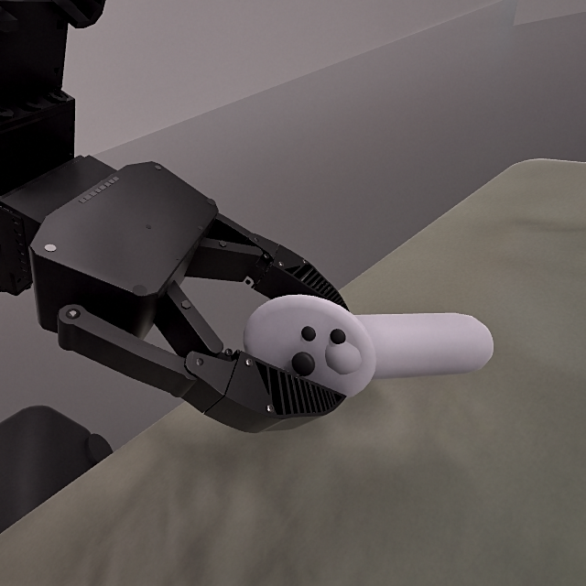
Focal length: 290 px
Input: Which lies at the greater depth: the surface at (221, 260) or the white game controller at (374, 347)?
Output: surface at (221, 260)
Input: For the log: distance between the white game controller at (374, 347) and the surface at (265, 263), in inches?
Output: 3.3
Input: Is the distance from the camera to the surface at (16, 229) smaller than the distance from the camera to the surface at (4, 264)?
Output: yes
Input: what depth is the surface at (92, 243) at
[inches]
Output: 4.2
